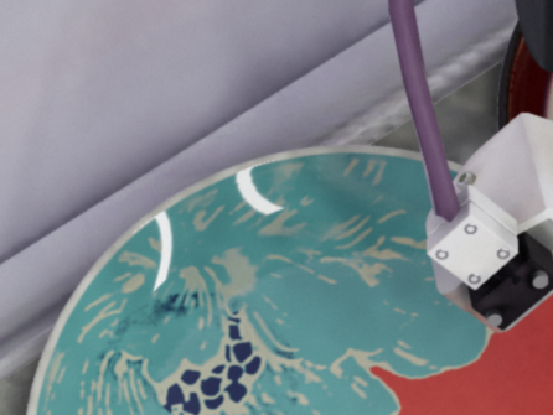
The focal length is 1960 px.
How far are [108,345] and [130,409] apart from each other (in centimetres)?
2.5

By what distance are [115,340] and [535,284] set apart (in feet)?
0.733

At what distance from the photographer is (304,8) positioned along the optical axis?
0.768 m

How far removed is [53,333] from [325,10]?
0.592 ft

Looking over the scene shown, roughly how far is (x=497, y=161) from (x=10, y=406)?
241mm

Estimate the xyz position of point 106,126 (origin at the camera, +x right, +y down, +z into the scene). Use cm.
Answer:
(-6.5, -3.1, 75.3)

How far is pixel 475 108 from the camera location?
749 mm

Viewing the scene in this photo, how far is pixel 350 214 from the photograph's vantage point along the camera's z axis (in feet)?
2.348

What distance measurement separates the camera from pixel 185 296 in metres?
0.710

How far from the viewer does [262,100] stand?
814mm

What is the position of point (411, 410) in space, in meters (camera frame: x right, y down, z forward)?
(0.047, 0.071, 0.687)

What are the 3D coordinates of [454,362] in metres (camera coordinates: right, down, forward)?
(0.063, 0.055, 0.693)

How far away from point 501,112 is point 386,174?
0.164 ft

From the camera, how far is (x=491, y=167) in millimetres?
551

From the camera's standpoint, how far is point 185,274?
2.334 ft

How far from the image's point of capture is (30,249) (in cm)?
77.3

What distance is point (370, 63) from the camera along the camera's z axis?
79.7 cm
